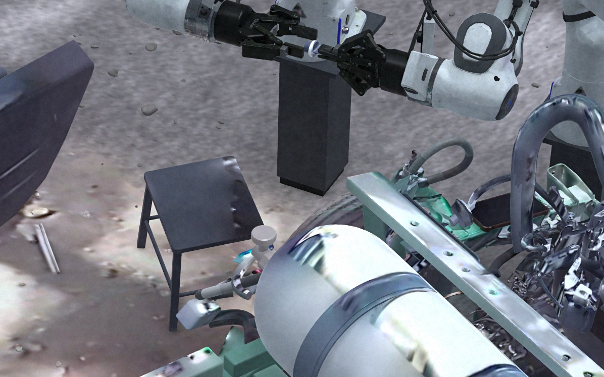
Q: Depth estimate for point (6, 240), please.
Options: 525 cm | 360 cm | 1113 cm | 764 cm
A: 525 cm
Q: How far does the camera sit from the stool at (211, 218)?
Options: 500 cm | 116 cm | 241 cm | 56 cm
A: 500 cm
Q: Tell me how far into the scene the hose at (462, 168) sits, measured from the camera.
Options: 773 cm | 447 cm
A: 447 cm
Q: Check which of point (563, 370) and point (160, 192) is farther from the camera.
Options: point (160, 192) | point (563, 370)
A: point (160, 192)
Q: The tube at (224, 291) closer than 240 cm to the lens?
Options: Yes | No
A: No
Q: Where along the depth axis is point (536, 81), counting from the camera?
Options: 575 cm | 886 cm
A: 575 cm
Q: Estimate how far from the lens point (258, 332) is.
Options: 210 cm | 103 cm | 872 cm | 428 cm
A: 428 cm
